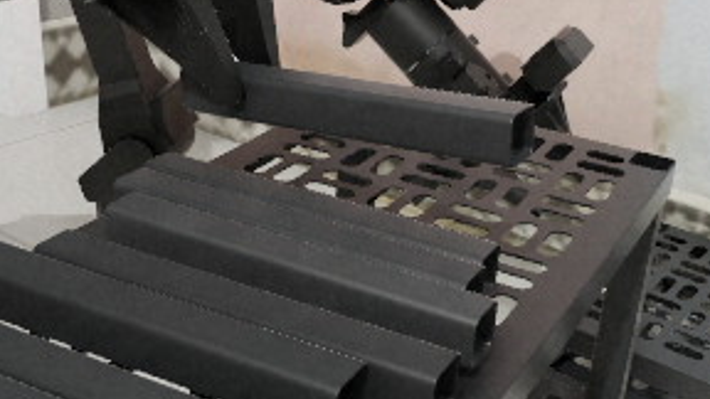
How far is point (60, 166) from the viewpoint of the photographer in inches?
44.08

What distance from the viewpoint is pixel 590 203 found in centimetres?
53.4

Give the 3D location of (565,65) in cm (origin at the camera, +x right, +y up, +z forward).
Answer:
(15.4, 9.8, 74.4)

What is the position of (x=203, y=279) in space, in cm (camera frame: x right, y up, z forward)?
(-5.6, -3.0, 38.4)

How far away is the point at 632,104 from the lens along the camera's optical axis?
900 millimetres

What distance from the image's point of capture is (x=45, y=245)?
403 millimetres

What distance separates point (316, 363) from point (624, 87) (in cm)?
63.6

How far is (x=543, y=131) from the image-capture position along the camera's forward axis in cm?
62.4

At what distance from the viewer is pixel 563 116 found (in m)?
0.807

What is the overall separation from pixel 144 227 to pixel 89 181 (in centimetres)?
46.0

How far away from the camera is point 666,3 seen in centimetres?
85.5

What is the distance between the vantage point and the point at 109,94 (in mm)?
857

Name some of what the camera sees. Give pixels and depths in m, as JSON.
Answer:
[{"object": "black bar", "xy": [368, 104], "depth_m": 0.432}]

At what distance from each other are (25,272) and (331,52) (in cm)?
74.6
